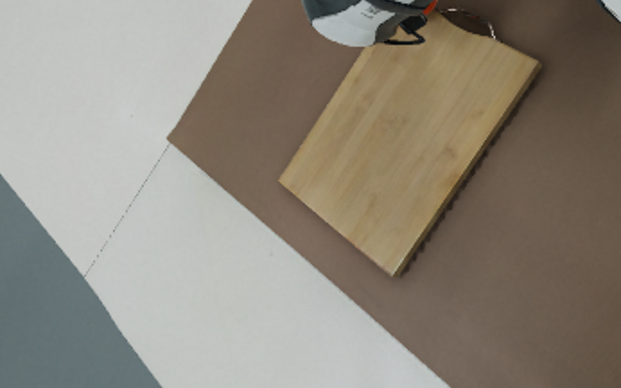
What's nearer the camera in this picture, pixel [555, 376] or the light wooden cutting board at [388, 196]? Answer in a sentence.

Looking at pixel [555, 376] and the light wooden cutting board at [388, 196], the camera sits closer to pixel [555, 376].

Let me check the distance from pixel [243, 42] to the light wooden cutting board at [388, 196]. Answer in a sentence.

The straight-line distance between pixel [243, 42] and the light wooden cutting board at [388, 196] is 40.7 cm.

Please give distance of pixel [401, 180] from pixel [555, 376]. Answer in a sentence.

Measured in 3D, the distance from pixel [401, 180] to pixel [555, 376] is 30.7 cm.

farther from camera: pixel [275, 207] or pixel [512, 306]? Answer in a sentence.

Of pixel [275, 207] and pixel [512, 306], the one with the larger depth is pixel [275, 207].

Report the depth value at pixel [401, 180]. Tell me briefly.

Pixel [401, 180] has a depth from the camera of 96.7 cm.

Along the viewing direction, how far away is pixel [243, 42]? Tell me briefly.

Measured from the camera, pixel [243, 42] is 120.7 cm away.

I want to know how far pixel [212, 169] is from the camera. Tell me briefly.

Measured from the camera, pixel [212, 169] is 117.1 cm away.

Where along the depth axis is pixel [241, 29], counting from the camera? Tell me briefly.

The depth of pixel [241, 29] is 122.0 cm.

